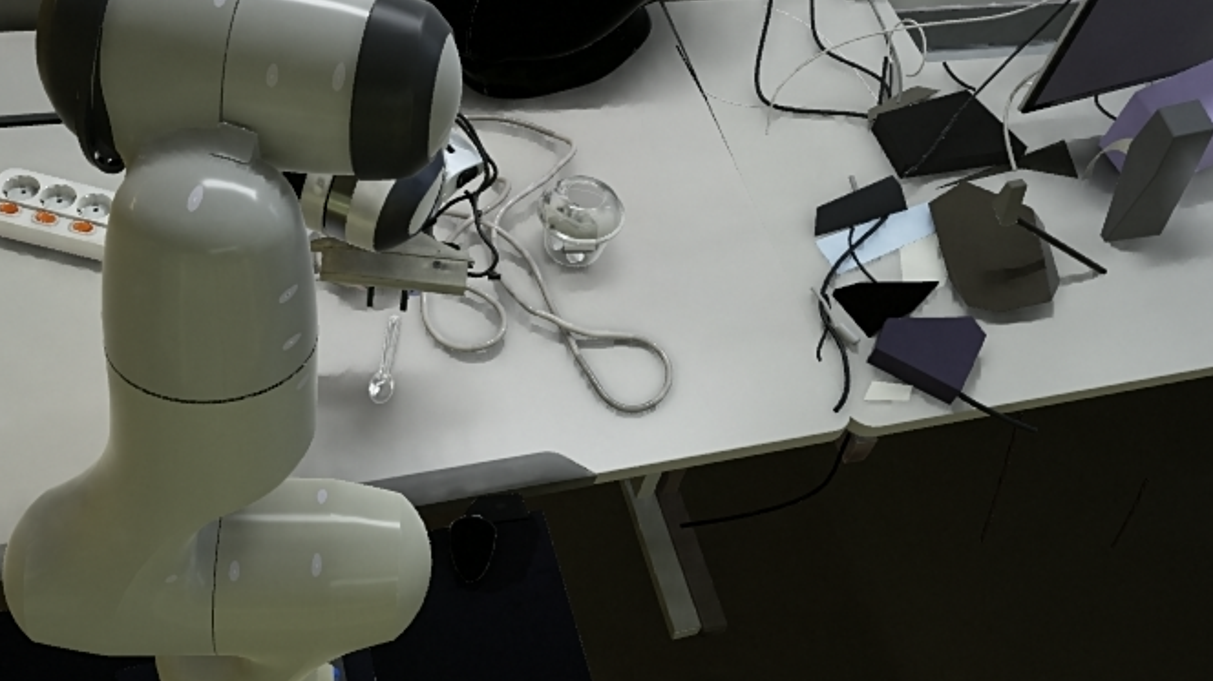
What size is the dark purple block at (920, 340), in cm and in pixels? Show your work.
Real size ≈ 11.5 cm
Opposite edges: (885, 323), (972, 366)
Size in pixels = √((972 − 885)² + (366 − 323)²) = 97 px
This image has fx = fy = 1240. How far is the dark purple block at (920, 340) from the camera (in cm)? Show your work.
Depth = focal length × real size ÷ size in pixels = 1240 × 11.5 ÷ 97 = 147.0 cm
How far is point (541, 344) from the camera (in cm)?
143.5
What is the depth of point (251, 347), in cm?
62.1
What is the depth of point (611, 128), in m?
1.680
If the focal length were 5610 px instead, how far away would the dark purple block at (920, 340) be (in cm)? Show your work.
Depth = focal length × real size ÷ size in pixels = 5610 × 11.5 ÷ 97 = 665.1 cm
